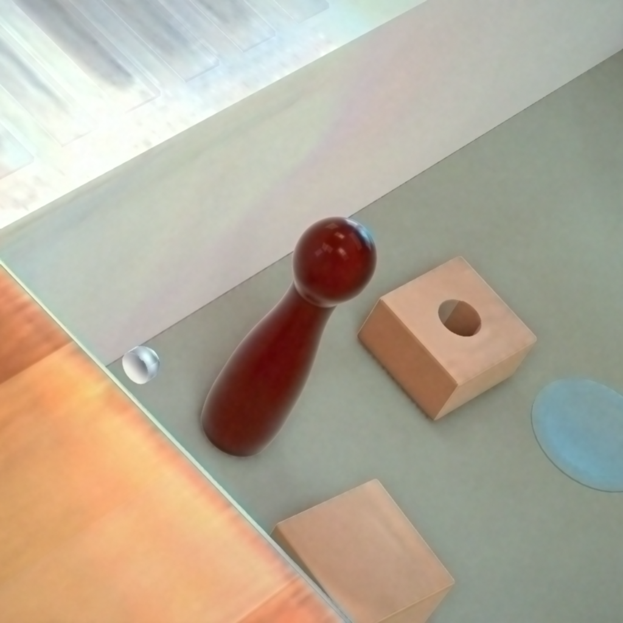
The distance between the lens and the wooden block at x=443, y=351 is 59 centimeters.
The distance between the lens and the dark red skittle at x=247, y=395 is 55 centimeters.
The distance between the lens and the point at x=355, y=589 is 52 centimeters.
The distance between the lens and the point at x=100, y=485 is 43 centimeters.
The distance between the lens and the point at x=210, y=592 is 43 centimeters.
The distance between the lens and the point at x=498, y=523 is 59 centimeters.
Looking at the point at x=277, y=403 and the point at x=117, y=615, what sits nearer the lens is the point at x=117, y=615.
